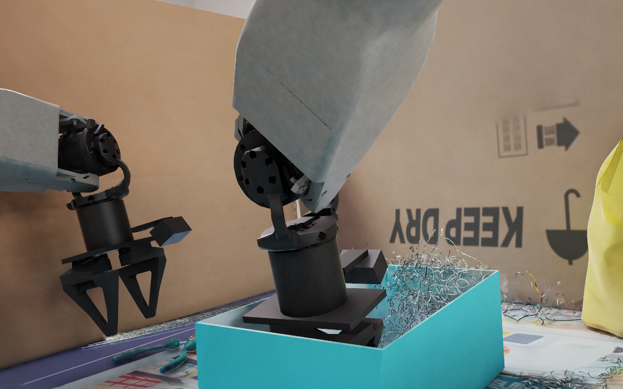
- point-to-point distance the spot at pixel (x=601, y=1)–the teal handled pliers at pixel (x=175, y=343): 0.721 m.
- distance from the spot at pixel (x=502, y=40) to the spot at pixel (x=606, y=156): 0.231 m.
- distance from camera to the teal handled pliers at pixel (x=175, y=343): 0.760 m.
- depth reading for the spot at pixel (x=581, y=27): 0.753 m.
